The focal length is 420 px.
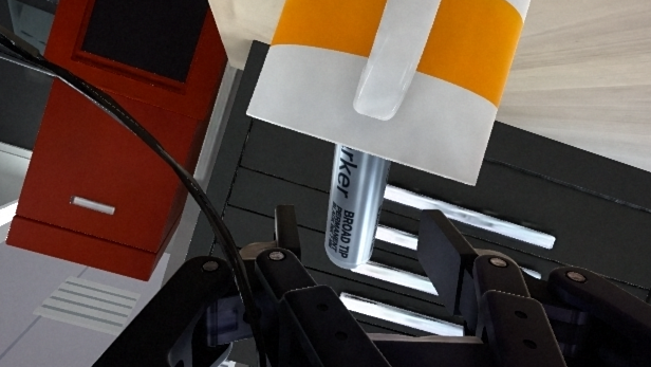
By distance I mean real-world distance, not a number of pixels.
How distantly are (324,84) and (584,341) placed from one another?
0.326 ft

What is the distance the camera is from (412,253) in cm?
59.8

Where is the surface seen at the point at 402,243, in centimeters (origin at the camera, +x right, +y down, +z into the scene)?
(9.7, 7.5, 58.0)

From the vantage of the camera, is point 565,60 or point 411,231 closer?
point 565,60

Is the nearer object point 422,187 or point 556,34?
point 556,34

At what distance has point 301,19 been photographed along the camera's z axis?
0.345ft

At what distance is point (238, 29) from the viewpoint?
45.9 cm

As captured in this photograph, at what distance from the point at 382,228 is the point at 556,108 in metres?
0.254

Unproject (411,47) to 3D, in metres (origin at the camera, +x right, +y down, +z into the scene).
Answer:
(0.014, -0.023, 0.069)

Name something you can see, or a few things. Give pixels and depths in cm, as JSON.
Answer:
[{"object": "grey pen", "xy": [356, 178], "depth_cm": 15.1}]

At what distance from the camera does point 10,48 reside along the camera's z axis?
7.0 cm

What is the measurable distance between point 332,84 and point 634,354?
0.307ft

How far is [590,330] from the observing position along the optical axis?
0.432 ft

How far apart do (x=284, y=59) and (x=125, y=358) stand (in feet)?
0.252

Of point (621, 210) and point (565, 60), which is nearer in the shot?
point (565, 60)

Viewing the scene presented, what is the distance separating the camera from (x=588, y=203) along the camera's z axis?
63.3 cm

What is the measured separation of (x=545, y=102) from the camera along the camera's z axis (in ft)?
1.254

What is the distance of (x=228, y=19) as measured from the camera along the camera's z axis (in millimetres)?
420
